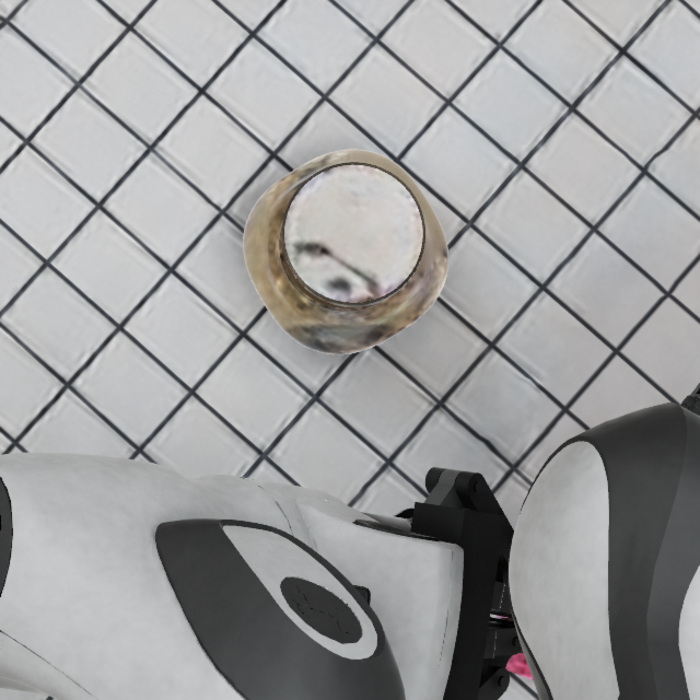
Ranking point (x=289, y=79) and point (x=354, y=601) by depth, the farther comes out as point (x=289, y=79).
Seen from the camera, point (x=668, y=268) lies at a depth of 101.5 cm.
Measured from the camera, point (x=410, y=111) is 102.0 cm away.
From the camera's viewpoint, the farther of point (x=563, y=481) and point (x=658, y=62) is point (x=658, y=62).
